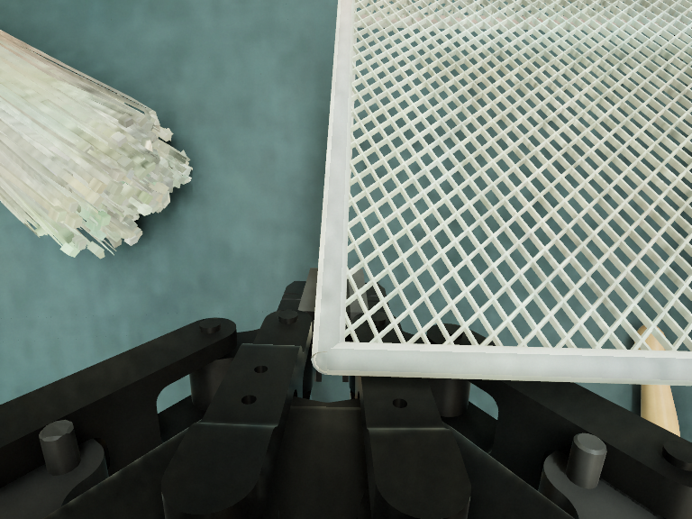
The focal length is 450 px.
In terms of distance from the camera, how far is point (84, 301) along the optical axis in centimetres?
24.3

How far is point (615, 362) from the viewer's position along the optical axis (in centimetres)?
7.3

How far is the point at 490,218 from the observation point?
23.8 centimetres

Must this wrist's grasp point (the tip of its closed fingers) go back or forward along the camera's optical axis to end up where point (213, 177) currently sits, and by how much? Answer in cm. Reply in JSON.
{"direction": "forward", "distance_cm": 9.4}

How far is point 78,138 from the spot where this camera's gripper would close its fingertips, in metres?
0.137

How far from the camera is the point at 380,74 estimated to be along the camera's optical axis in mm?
247

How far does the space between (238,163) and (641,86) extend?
0.187 meters

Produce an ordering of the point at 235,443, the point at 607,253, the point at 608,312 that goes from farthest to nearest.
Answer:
1. the point at 608,312
2. the point at 607,253
3. the point at 235,443

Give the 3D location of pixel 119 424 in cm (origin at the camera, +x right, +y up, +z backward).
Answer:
(-4.3, -3.2, -8.6)

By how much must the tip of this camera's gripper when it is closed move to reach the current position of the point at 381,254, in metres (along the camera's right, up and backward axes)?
(0.011, 0.016, 0.062)

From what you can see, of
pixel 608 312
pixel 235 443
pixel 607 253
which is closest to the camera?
pixel 235 443

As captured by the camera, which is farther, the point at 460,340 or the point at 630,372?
the point at 460,340

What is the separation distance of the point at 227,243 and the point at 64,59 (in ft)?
0.472

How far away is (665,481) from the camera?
6.7cm

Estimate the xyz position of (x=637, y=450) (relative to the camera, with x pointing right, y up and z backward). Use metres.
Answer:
(0.047, -0.031, -0.072)

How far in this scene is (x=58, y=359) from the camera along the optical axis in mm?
241

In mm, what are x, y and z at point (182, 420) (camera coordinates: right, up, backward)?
(-38, -38, -105)

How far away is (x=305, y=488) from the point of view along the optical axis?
2.55 inches

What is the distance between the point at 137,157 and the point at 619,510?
0.660 feet

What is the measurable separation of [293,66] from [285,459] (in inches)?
8.97

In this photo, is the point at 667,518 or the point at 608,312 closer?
the point at 667,518

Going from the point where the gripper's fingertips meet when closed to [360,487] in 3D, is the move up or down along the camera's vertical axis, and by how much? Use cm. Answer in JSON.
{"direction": "down", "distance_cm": 1.9}

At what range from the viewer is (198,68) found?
25.1 cm

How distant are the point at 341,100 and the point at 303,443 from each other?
0.083 m

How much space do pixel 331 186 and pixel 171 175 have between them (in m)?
0.149

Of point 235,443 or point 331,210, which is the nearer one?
point 235,443

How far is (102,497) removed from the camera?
6.2cm
